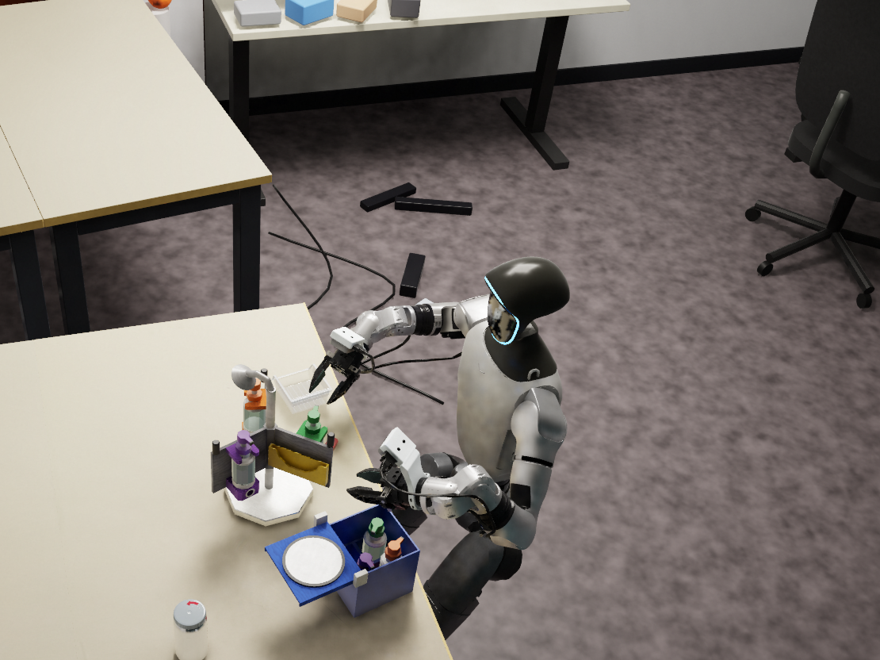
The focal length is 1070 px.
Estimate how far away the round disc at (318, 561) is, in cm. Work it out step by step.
Physical size ≈ 10.3 cm
Endpoints: (282, 561), (344, 561)
Apparent size = 344 - 282 = 62 px
Depth = focal length · physical size / apparent size = 1070 · 10.3 / 62 = 177.8 cm
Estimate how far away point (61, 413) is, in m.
2.13
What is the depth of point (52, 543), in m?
1.90
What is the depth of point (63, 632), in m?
1.77
